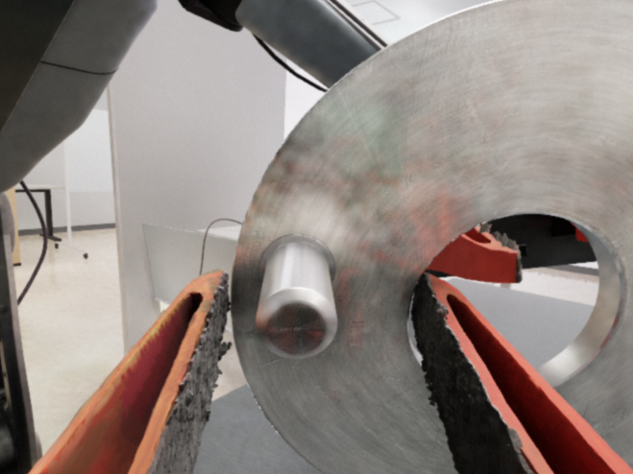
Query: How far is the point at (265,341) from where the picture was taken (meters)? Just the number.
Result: 0.070
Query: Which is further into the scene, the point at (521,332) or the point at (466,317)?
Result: point at (521,332)
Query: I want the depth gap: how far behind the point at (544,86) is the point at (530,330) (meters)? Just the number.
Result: 0.508
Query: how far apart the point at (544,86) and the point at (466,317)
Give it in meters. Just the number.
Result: 0.049
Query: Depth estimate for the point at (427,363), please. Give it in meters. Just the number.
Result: 0.086
